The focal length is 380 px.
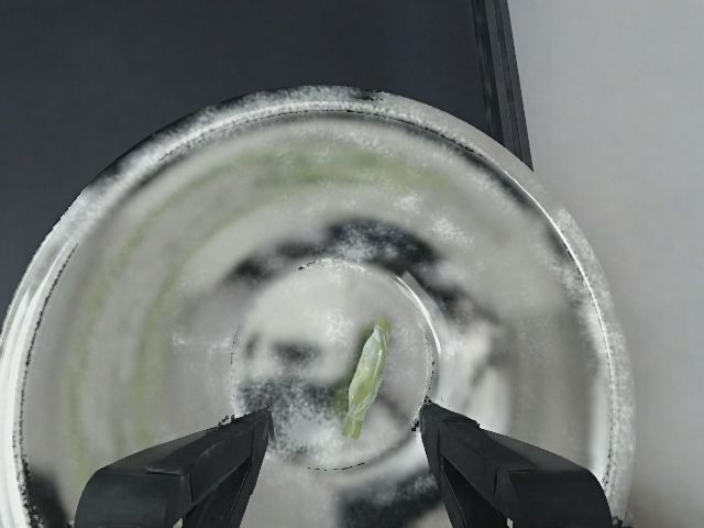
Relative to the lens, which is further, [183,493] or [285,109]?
[285,109]

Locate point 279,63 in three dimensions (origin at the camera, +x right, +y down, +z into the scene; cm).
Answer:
(-4.9, -13.7, 26.0)

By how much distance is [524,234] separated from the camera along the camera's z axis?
0.190 metres

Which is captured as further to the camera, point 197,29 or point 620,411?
point 197,29

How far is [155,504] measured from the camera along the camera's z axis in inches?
3.17

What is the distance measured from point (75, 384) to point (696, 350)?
26.1cm

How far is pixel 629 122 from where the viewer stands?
0.674 feet

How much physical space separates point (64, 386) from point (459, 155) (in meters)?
0.189

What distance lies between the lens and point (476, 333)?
222mm

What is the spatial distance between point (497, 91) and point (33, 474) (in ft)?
1.036

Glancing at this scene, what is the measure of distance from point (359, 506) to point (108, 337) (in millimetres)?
148

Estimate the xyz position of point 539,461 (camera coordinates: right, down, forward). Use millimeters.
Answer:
(46, 48, 93)

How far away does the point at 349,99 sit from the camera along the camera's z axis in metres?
0.173

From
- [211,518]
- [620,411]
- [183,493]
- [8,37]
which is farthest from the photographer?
[8,37]

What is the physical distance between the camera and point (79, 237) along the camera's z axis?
139mm

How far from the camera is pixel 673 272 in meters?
0.182

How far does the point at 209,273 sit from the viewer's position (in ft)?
0.659
